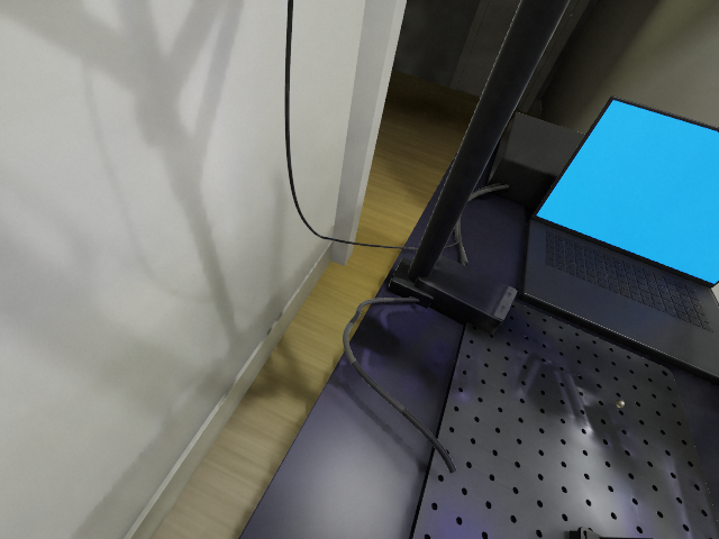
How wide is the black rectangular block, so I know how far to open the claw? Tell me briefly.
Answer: Best guess: 0.087 metres.
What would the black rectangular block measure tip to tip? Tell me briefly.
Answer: Maybe 0.124 metres.
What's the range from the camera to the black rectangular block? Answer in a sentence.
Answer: I'd say 0.432 metres.
